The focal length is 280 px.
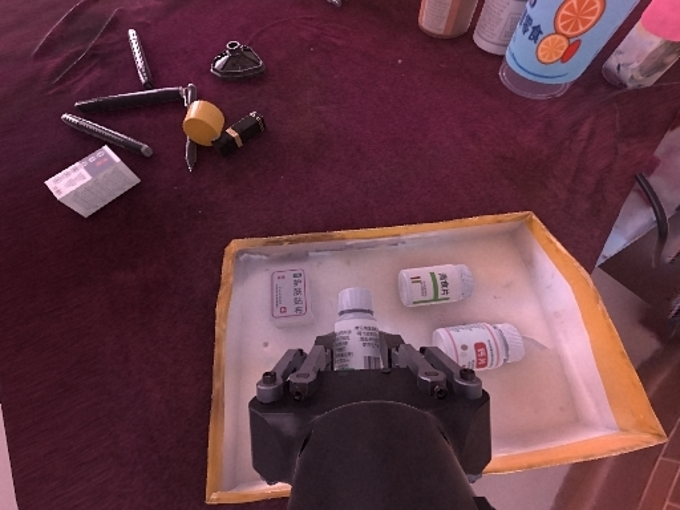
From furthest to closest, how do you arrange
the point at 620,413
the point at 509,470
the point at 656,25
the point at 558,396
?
the point at 656,25 → the point at 558,396 → the point at 620,413 → the point at 509,470

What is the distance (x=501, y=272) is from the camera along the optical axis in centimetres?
28.1

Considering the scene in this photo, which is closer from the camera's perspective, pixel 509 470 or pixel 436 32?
pixel 509 470

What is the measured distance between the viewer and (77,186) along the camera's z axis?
0.30 m

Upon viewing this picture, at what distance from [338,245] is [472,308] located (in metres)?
0.14

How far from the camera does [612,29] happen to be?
0.31 m

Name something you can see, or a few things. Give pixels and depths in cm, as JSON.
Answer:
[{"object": "small white medicine box", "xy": [295, 312], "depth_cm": 23.4}, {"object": "yellow round container", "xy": [215, 114], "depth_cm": 34.6}, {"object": "printed box", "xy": [100, 187], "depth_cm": 31.6}]

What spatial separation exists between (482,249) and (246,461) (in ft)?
0.93

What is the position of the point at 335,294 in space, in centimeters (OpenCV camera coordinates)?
(-0.4, 3.8, 27.6)

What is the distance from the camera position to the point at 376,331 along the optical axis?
20.8cm

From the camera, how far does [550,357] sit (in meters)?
0.25

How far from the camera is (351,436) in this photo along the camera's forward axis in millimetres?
71

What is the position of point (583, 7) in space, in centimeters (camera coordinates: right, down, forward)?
(24.9, -25.3, 29.0)

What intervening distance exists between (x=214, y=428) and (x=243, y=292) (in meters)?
0.11

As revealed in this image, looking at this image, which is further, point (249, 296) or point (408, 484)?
point (249, 296)

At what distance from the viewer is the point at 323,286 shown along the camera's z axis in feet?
0.92

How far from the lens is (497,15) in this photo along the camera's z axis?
39.1cm

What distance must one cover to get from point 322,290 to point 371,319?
0.08m
